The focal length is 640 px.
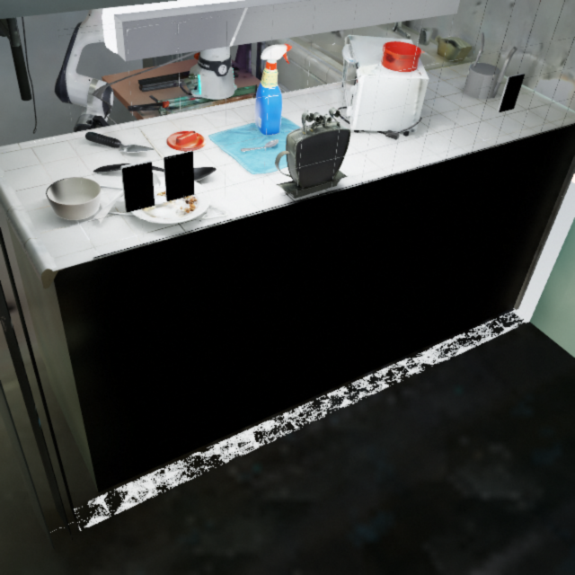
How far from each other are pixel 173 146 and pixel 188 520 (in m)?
1.164

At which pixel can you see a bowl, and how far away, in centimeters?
(62, 194), 167.5 centimeters

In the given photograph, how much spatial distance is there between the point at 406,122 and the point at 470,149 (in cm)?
22.4

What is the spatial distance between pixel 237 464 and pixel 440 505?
69.2 cm

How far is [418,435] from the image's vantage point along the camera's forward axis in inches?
92.57

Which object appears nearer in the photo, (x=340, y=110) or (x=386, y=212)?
(x=386, y=212)

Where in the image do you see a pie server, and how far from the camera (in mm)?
(92, 137), 1908 mm

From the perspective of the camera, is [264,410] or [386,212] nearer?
[386,212]

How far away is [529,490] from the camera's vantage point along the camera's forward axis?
220.5cm

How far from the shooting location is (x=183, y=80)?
258.7 cm

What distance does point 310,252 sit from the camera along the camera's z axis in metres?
1.942

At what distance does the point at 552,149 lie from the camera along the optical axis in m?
2.330

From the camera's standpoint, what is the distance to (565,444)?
2369 millimetres

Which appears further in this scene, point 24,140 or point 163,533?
point 24,140

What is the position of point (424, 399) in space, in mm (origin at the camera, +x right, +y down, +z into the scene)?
(529, 432, 2485)

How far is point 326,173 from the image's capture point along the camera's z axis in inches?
70.54

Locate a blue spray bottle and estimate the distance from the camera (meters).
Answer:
(261, 119), 2.026 meters

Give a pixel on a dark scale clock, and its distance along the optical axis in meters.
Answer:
(309, 181), 1.773 meters

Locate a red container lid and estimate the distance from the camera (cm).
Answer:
(199, 142), 198.3 cm

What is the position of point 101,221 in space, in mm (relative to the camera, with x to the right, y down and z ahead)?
(-465, -165, 1605)

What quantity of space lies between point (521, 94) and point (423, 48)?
518 millimetres

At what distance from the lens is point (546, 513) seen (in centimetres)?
214.4
